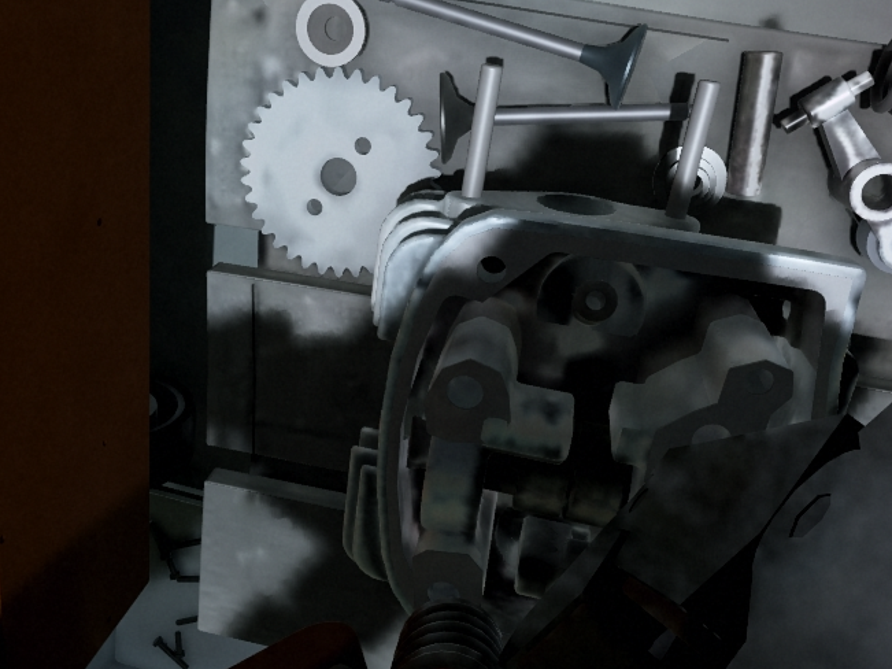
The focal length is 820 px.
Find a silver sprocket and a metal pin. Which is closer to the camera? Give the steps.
Silver sprocket: at (391, 173), depth ~ 26.1 cm
Metal pin: at (750, 111), depth ~ 23.2 cm
Depths: 23.2 < 26.1
Closer to the camera: metal pin
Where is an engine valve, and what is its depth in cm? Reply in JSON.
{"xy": [681, 110], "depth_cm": 23.9}
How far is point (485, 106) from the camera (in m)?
0.209
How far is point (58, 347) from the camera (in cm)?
41.0
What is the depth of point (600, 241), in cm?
19.1
